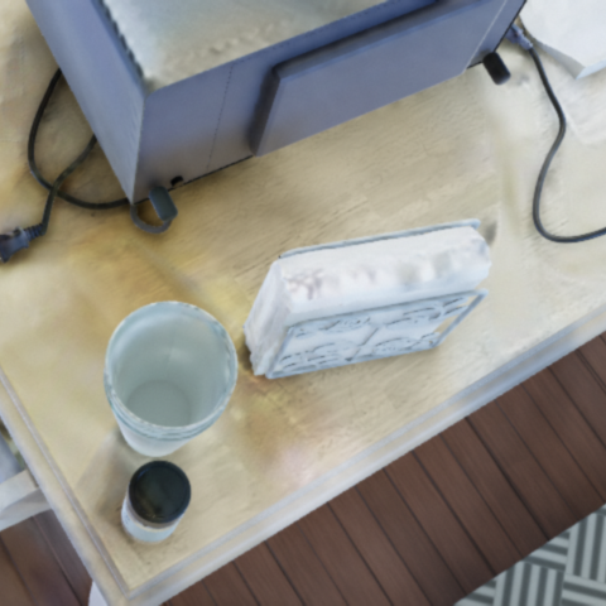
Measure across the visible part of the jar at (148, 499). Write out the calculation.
Physical span ≈ 4.3 cm
Edge pixels: (126, 488), (182, 516)
Span in pixels = √((182 − 126)² + (516 − 488)²) = 63 px
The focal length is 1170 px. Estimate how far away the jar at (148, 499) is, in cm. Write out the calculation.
Depth = focal length × physical span / span in pixels = 1170 × 4.3 / 63 = 79.9 cm
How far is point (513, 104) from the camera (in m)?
1.06
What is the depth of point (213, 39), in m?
0.82
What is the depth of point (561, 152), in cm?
105.2
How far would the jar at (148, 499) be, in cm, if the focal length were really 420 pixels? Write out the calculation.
Depth = focal length × physical span / span in pixels = 420 × 4.3 / 63 = 28.7 cm
